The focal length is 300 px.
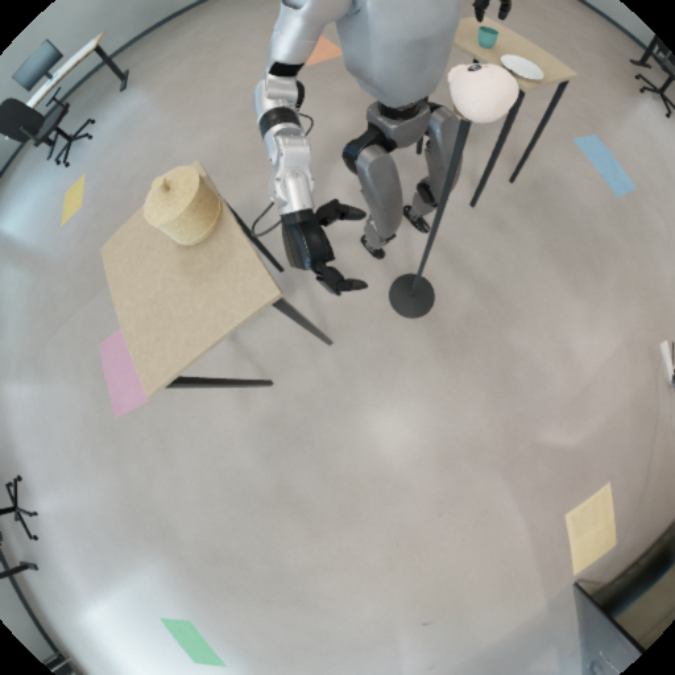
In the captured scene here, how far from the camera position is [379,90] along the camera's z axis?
40.8 centimetres

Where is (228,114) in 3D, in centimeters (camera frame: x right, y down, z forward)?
(-71.9, -147.7, 153.3)

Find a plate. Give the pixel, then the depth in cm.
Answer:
[524,66], 51.6 cm

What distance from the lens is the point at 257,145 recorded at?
4.719ft

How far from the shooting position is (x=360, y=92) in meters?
1.41

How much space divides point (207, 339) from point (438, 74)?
0.67 m

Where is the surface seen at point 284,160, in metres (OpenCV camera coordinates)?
(-0.068, -0.225, 0.336)

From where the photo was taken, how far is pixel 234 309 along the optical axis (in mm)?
514

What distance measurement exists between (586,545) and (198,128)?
3.34 metres

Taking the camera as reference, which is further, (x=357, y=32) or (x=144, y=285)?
(x=144, y=285)

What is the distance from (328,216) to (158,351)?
41.1 centimetres

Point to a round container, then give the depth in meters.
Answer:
(197,230), 0.514 meters

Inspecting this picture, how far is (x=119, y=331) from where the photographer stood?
139.3cm

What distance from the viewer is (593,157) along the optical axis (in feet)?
3.78

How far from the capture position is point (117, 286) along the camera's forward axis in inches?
22.47

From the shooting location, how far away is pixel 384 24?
258mm

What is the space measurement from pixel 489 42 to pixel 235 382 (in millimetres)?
1332

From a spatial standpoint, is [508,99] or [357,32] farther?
[357,32]

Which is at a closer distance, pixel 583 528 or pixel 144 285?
pixel 144 285

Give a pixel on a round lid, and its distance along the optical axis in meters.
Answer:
[177,183], 0.450 meters
